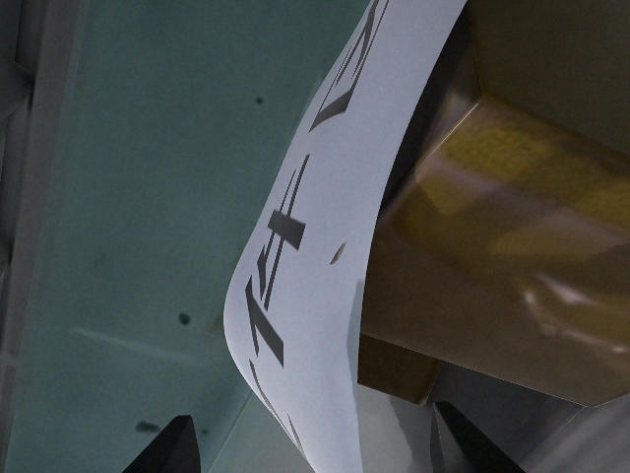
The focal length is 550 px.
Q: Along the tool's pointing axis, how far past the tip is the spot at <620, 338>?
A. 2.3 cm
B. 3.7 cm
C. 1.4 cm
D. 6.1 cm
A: B.
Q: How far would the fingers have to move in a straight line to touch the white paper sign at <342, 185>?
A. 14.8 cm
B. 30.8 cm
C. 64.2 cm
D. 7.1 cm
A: D.
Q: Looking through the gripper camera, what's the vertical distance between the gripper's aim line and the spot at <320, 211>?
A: up 1.5 cm
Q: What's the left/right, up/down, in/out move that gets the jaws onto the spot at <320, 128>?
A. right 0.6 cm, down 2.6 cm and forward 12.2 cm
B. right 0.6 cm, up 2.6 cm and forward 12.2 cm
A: B.
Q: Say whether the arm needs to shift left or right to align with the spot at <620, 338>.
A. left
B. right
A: B.
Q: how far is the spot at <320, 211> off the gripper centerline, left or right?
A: right 0.4 cm
